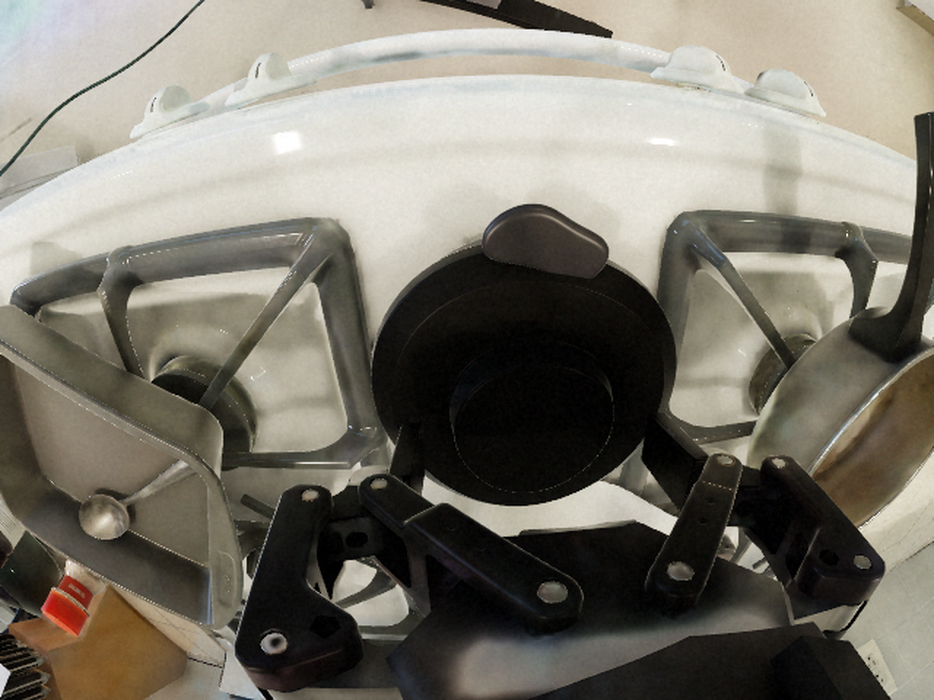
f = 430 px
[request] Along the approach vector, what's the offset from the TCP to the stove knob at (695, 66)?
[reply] ~7.3 centimetres
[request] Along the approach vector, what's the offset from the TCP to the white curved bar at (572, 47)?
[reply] ~15.5 centimetres
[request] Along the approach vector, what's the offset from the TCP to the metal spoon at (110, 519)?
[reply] ~3.7 centimetres
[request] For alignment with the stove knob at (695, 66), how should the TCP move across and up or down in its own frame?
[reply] right 10.9 centimetres / up 18.4 centimetres
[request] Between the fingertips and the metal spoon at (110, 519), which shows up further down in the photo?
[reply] the metal spoon at (110, 519)
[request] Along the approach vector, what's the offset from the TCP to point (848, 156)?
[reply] ~1.6 centimetres
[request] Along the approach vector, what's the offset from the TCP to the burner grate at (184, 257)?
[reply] ~2.6 centimetres
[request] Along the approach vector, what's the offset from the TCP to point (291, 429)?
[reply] ~9.2 centimetres
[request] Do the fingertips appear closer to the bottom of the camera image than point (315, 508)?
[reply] no
